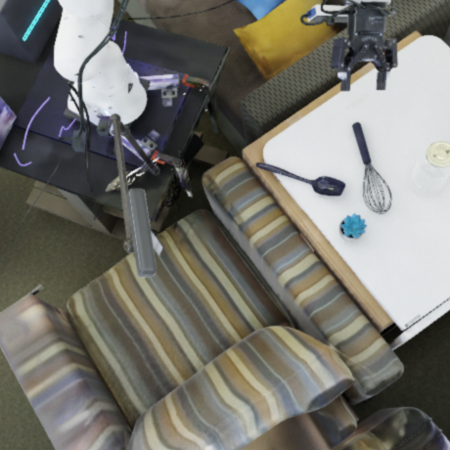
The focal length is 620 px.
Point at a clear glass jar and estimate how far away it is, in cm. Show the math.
Location: (433, 181)
Edges: (415, 164), (446, 179)
Span in pixels = sqrt((446 - 415)**2 + (179 - 164)**2) = 34 px
True span ~ 8.5 cm
Depth = focal length * true span / span in pixels = 620 * 8.5 / 34 = 155.0 cm
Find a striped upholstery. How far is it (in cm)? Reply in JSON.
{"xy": [278, 363], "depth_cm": 152.1}
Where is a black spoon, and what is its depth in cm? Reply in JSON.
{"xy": [337, 189], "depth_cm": 162.7}
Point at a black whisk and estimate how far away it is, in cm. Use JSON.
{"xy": [362, 143], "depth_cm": 165.2}
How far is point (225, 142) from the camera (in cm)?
250.4
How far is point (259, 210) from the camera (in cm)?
172.5
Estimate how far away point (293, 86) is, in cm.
182.6
